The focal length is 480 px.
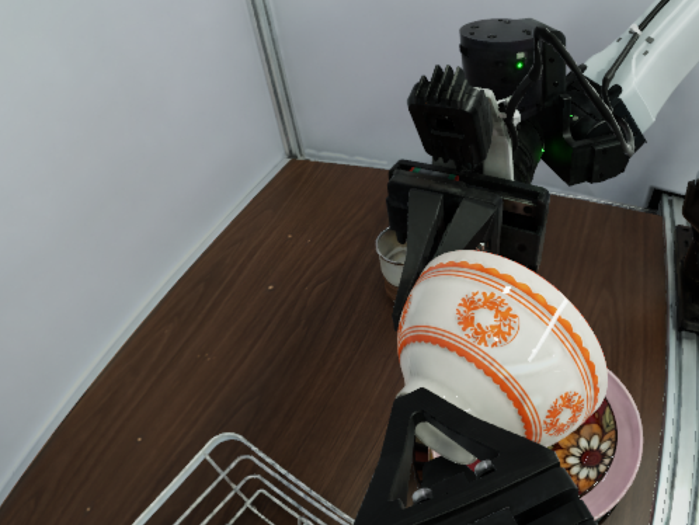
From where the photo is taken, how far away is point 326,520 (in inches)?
16.99

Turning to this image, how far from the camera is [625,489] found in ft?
1.081

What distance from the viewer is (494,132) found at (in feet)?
0.831

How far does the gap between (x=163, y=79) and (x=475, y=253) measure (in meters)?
0.637

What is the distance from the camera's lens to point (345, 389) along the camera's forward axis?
1.787ft

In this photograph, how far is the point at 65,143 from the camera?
1.787 ft

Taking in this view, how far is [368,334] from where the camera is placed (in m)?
0.599

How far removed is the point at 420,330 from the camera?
0.685 ft

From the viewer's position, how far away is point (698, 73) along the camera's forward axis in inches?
21.72

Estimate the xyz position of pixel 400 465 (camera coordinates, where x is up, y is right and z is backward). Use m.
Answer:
(-0.070, 0.018, -0.157)

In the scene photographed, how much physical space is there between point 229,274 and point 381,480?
0.610 metres

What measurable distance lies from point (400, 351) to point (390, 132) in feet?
2.390

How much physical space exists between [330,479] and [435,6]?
0.685 metres

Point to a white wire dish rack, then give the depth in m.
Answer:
[146, 515], 0.342 m

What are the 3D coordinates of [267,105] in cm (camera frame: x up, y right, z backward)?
(31.0, -16.3, -91.7)

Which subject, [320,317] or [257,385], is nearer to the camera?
[257,385]

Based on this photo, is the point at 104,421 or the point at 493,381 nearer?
the point at 493,381
